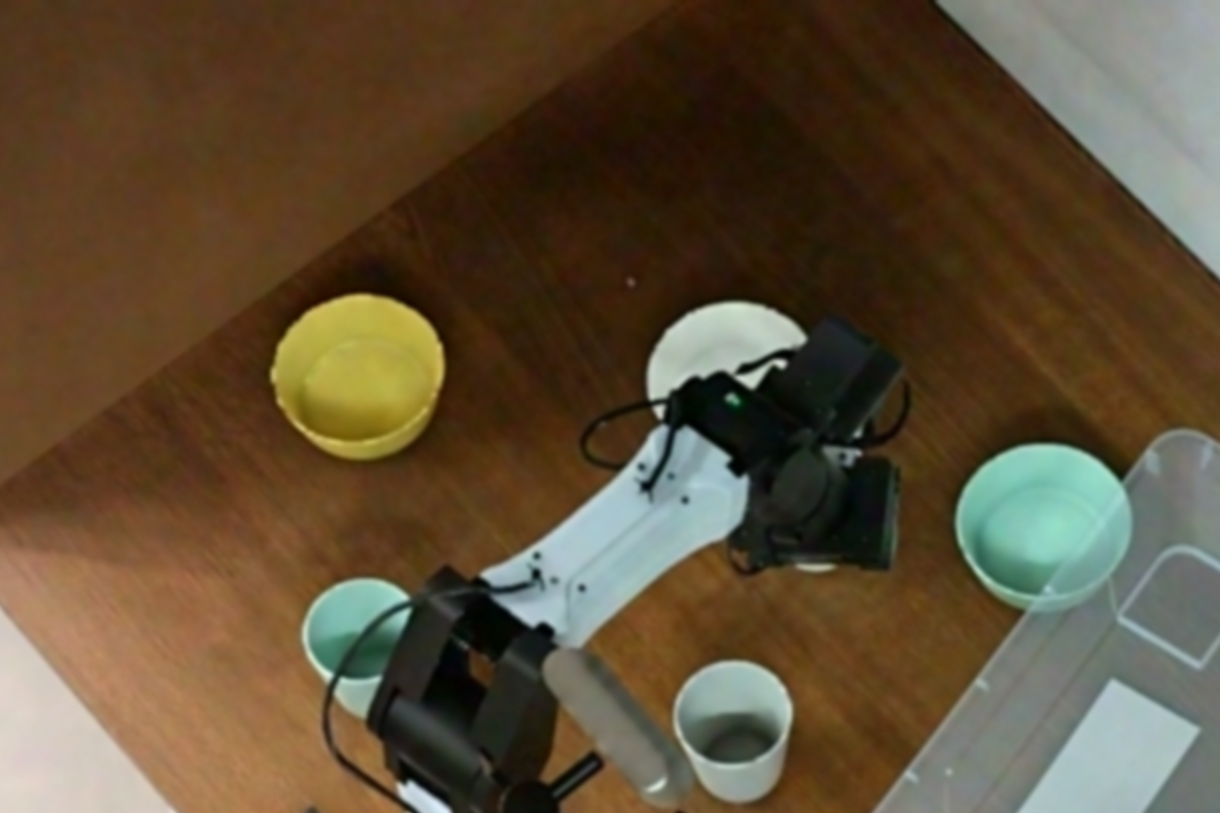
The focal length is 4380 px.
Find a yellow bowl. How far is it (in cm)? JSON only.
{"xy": [357, 357], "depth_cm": 309.1}
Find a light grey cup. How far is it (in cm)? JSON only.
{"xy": [715, 709], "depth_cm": 293.4}
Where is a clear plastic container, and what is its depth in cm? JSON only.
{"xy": [1200, 743], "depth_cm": 294.8}
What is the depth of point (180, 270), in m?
3.014
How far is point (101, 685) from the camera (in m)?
2.986
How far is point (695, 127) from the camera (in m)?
3.175
